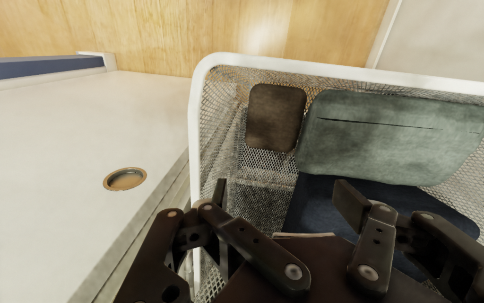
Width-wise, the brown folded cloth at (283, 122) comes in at 3.5in.
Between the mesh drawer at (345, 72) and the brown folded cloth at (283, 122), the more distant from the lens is the brown folded cloth.
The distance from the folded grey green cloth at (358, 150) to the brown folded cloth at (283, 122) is 4.5in.
